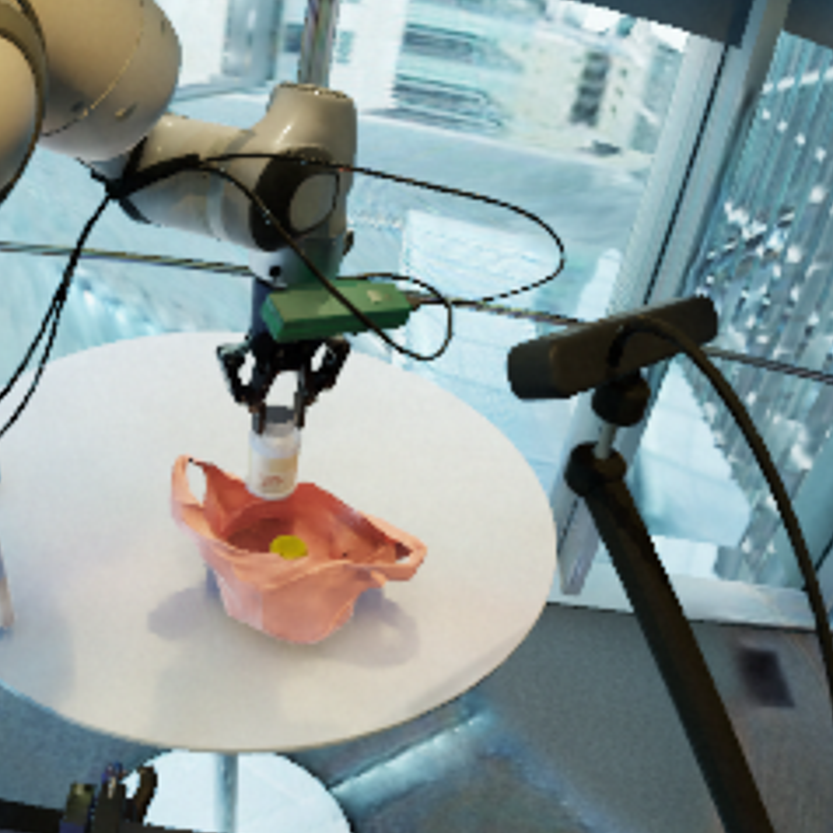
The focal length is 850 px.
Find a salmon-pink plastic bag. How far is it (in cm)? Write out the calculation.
Location: (250, 593)
Opposite edges: (168, 498), (360, 594)
Span in the image = √((360 − 168)² + (594 − 498)²) = 215 px
Real span ≈ 23.6 cm
Distance from the camera = focal length × real span / span in the image = 850 × 23.6 / 215 = 93.3 cm
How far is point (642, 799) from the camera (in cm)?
213.0
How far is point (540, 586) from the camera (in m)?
1.103
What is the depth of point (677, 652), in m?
0.461
